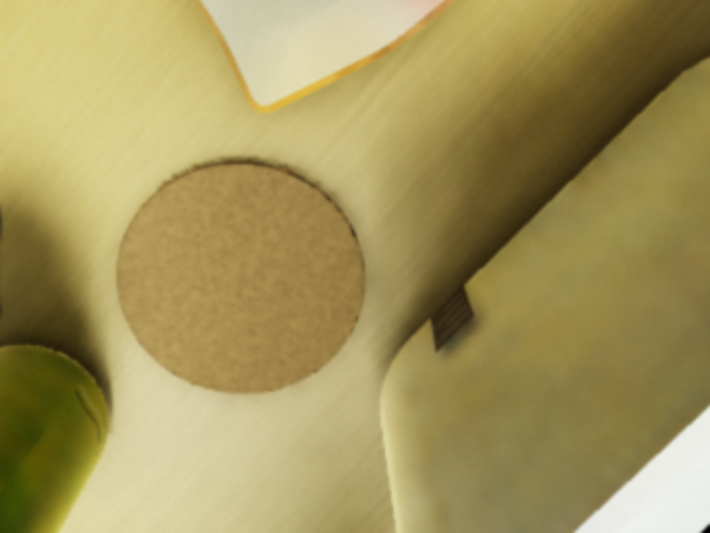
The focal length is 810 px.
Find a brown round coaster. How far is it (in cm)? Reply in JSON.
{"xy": [244, 302], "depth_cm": 33.8}
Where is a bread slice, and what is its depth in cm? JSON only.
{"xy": [288, 3], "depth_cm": 30.2}
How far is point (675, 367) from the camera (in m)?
0.194
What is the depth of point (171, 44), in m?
0.323
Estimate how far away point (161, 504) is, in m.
0.357
